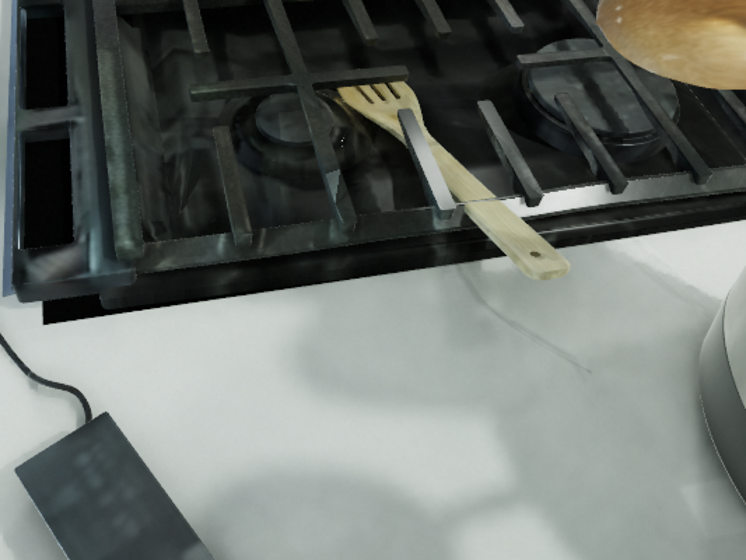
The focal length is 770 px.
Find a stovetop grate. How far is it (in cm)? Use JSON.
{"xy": [426, 220], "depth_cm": 45.6}
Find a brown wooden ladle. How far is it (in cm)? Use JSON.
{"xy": [659, 6], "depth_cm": 27.0}
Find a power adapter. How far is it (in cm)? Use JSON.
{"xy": [90, 522], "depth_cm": 32.4}
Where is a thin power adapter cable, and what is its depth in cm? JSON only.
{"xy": [87, 408], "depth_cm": 38.4}
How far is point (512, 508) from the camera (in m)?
0.372
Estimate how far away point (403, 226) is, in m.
0.453
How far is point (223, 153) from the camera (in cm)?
46.7
